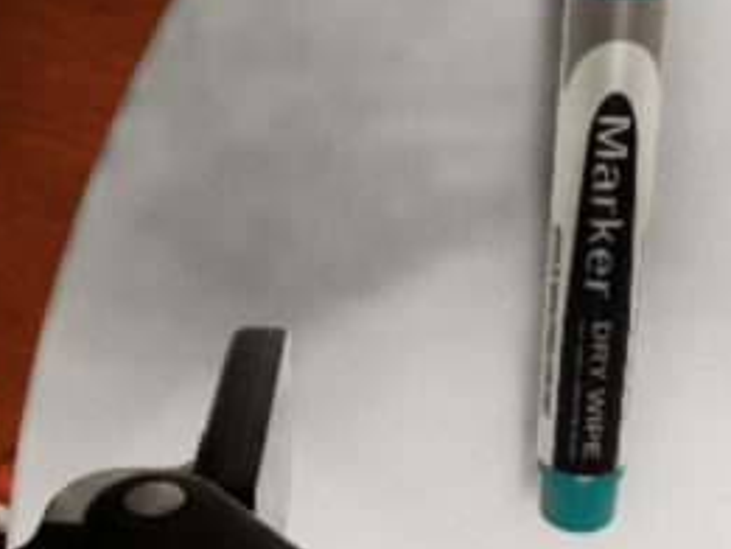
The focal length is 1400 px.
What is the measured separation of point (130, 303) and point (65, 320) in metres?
0.012

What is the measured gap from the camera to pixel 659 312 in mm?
249

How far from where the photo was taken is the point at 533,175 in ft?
0.788

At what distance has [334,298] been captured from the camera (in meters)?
0.250

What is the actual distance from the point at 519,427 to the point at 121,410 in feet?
0.240

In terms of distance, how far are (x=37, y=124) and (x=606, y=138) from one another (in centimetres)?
83.3

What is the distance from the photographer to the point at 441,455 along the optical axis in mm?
261

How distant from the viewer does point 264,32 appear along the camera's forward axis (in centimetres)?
23.2

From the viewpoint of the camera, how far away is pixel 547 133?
237mm

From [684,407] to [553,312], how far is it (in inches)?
1.49

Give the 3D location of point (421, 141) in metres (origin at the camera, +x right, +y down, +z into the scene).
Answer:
(0.010, -0.023, 0.238)

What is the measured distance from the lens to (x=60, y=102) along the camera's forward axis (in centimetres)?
99.6

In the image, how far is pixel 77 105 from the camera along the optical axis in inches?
39.21

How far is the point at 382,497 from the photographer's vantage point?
0.265 metres

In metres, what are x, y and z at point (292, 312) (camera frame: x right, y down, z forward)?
(-0.013, 0.007, 0.251)

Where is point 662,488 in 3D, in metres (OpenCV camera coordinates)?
(0.056, 0.040, 0.262)
